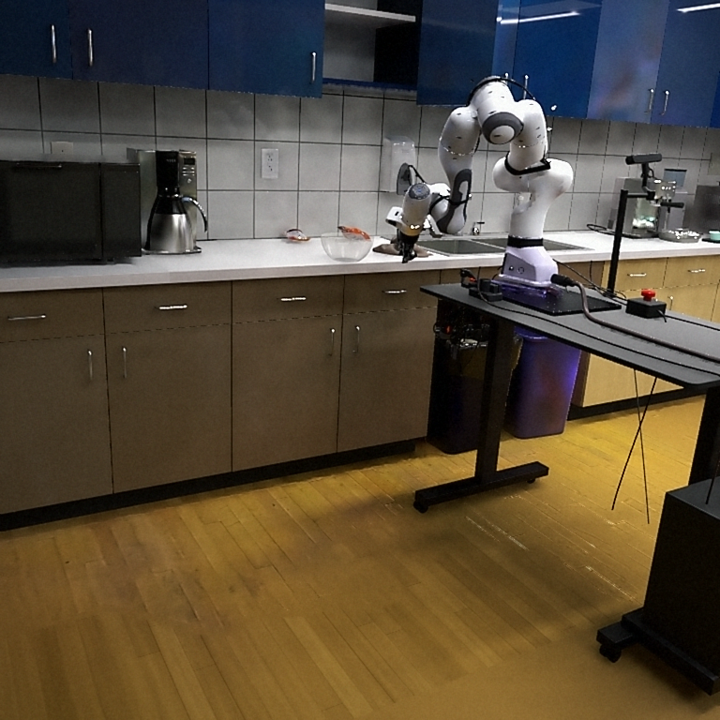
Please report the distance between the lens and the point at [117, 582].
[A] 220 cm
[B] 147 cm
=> [A]
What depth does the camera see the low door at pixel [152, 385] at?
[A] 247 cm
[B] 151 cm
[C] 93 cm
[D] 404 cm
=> [A]
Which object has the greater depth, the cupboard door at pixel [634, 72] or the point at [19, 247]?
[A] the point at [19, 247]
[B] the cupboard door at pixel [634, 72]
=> [B]
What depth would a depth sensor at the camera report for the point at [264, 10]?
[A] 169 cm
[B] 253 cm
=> [B]
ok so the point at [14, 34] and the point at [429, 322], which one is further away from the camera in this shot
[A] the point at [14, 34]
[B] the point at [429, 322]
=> [B]
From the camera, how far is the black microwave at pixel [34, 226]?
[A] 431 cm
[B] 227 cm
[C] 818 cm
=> [B]
